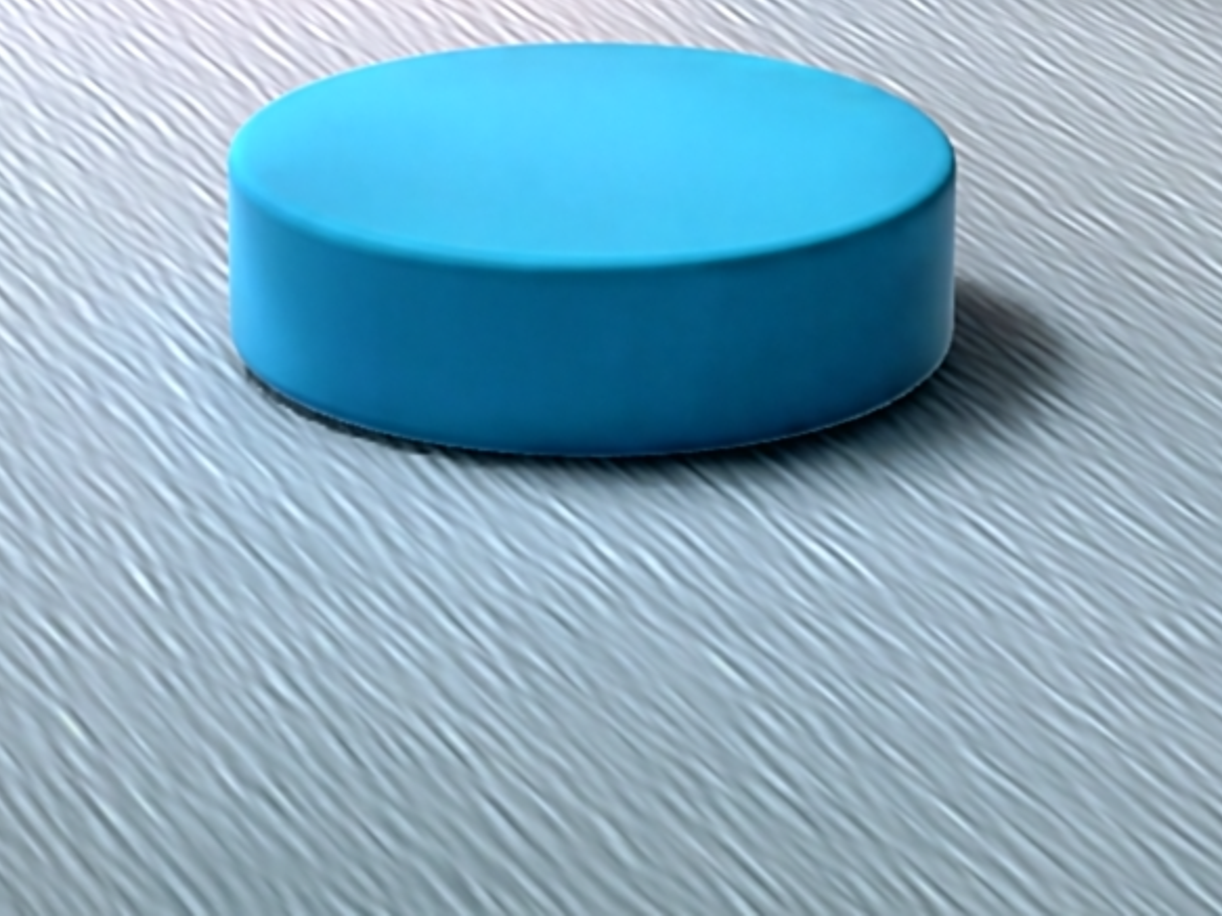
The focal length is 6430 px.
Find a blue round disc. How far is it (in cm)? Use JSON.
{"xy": [824, 288], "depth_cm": 43.0}
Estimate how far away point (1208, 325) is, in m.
0.456
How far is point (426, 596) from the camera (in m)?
0.406
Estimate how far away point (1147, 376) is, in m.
0.446
